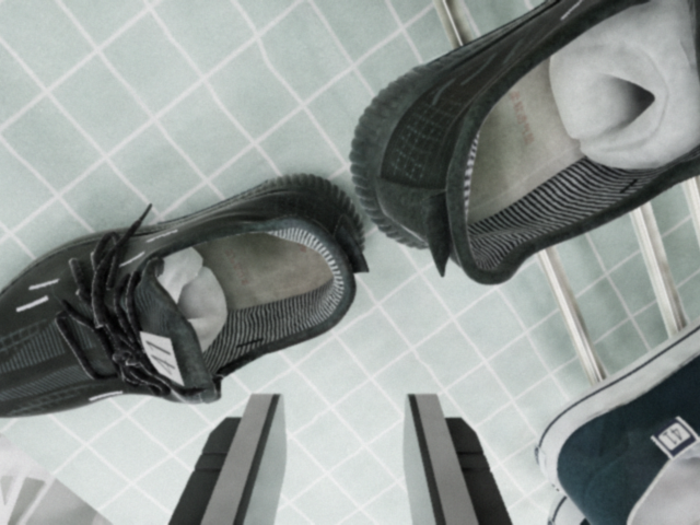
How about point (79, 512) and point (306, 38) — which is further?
point (79, 512)

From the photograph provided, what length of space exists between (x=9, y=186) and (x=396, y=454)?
33.6cm

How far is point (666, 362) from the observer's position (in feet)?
0.864

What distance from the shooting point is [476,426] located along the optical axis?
0.371 metres

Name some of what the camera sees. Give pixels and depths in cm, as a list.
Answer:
- black shoe [242, 284]: 28.3 cm

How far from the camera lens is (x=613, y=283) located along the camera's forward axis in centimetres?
35.1

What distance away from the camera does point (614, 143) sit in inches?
7.22

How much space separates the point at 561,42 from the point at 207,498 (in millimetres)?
163

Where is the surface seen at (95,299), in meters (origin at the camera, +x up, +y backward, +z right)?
(-0.018, -0.218, -0.125)

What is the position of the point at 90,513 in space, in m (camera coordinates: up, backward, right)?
(-0.304, -0.539, -0.315)

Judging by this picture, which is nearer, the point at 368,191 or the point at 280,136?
the point at 368,191

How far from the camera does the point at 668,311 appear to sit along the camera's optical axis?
10.91 inches

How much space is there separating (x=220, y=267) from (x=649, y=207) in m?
0.257

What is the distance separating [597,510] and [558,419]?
0.054 meters

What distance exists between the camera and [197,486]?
81 millimetres

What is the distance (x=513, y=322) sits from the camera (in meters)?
0.347

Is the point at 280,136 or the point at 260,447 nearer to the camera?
the point at 260,447

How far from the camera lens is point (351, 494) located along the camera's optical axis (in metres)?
0.373
